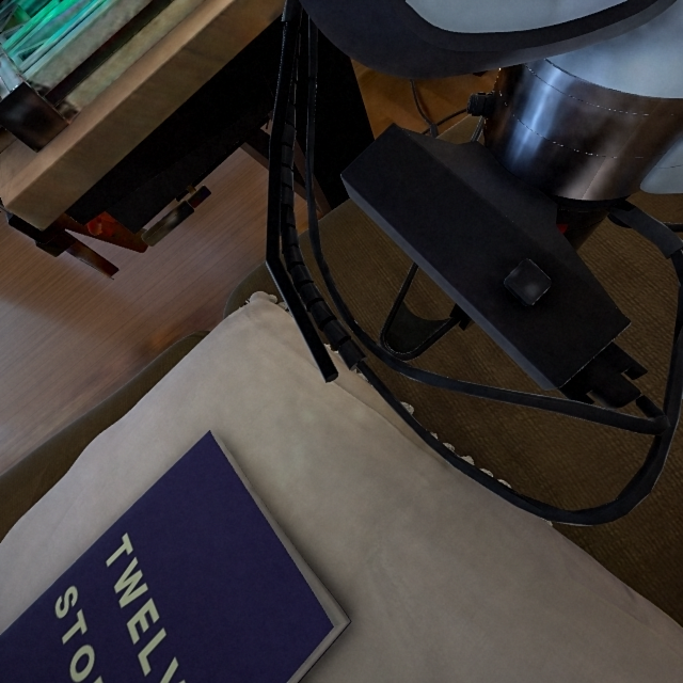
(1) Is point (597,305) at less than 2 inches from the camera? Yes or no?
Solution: no
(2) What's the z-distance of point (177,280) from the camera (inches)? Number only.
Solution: 51.4
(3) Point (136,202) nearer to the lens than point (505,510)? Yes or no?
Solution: no
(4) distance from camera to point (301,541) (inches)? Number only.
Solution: 9.2
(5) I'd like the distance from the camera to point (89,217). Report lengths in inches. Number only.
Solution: 14.8
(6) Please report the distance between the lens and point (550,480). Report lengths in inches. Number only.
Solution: 13.1
